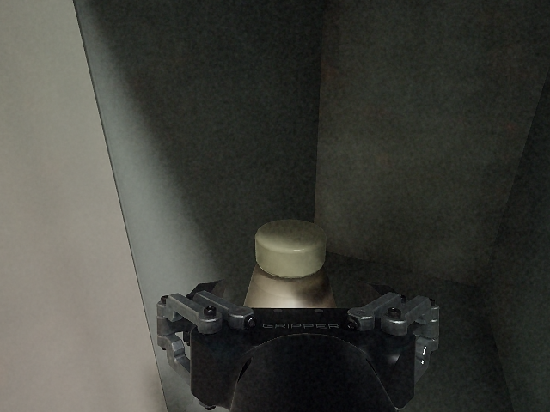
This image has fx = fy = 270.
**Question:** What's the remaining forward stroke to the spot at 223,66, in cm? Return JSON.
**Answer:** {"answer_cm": 9.4}

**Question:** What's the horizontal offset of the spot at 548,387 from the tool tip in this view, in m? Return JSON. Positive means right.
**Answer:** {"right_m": 0.277}

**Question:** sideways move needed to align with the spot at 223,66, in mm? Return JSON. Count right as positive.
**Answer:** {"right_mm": -74}

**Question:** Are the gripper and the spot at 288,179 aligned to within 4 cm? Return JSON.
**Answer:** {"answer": false}

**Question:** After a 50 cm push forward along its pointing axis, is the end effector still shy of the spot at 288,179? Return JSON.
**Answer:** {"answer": false}

